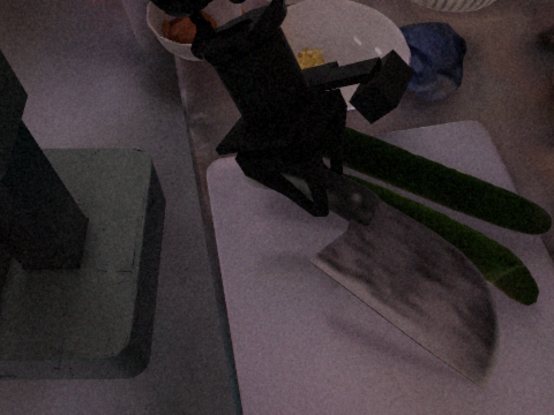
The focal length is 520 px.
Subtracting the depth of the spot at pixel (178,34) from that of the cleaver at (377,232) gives -7.8 inches.
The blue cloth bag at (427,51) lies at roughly 24.0 inches from the camera.
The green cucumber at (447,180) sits 20.7 inches from the camera.
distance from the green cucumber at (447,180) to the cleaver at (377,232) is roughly 5.2 inches
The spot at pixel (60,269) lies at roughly 43.2 inches from the camera.
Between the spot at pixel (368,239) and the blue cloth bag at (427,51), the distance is 11.3 inches.
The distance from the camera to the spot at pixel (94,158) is 48.5 inches.
